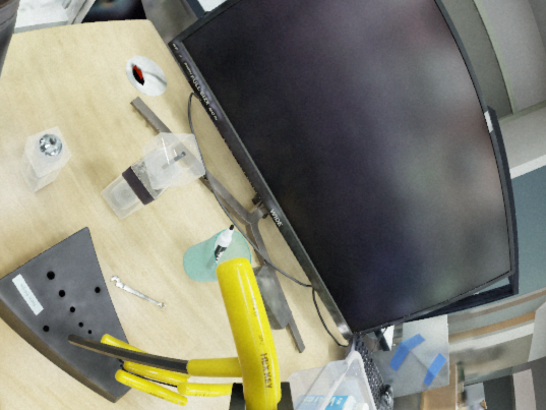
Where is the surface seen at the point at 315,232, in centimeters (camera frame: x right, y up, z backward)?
(7.8, -5.0, -52.7)

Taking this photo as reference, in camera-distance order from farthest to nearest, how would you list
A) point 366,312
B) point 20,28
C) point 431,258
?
point 366,312
point 431,258
point 20,28

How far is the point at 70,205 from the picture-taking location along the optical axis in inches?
11.73

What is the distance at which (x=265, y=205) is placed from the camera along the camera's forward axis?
51.9 centimetres

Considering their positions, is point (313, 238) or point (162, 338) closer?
point (162, 338)

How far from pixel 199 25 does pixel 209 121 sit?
0.691 ft

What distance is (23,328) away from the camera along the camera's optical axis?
7.53 inches

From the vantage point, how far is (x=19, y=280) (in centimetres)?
19.3

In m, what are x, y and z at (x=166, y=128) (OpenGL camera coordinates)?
(-0.178, 0.127, -0.449)

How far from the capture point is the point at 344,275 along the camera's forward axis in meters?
0.556

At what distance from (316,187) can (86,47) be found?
46.4 centimetres

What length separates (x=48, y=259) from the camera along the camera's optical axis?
22.4cm

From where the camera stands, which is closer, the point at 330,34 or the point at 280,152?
the point at 330,34

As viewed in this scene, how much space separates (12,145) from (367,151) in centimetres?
51.0

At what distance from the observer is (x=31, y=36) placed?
272 millimetres

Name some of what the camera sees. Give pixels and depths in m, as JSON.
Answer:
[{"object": "black monitor", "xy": [290, 64], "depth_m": 0.413}]

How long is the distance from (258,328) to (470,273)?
586mm

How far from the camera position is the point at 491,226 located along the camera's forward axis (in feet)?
1.501
